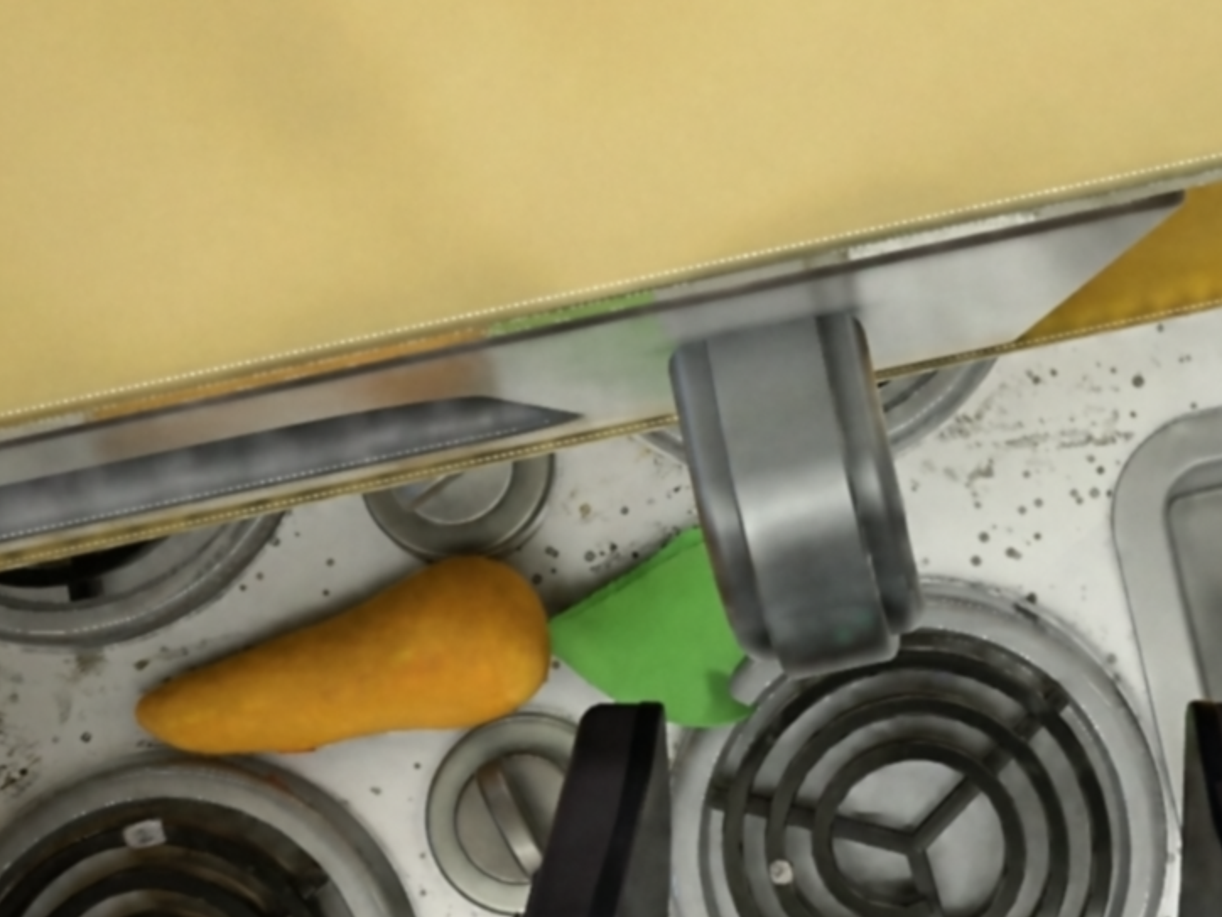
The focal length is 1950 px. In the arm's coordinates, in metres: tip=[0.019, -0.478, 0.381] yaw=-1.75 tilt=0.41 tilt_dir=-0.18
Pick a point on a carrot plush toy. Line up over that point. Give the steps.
Carrot plush toy: at (437, 632)
Going straight down, the gripper lands at: (885, 566)
Error right in the image ≈ -0.113 m
Error up in the image ≈ -0.014 m
Image right, in the arm's axes = (cos(yaw), sin(yaw)) = (cos(-1.75), sin(-1.75)) = (-0.178, -0.984)
Image up, in the arm's axes = (-sin(yaw), cos(yaw)) = (0.984, -0.178)
Move = error right · image right + error up · image up = -0.113 · (-0.178, -0.984) + (-0.014) · (0.984, -0.178) = (0.006, 0.114) m
New position = tip + move = (0.019, -0.478) + (0.006, 0.114) = (0.025, -0.364) m
Length of the move = √(0.006² + 0.114²) = 0.114 m
Lined up before moving (within 0.02 m)? 0.114 ≥ 0.02, so no
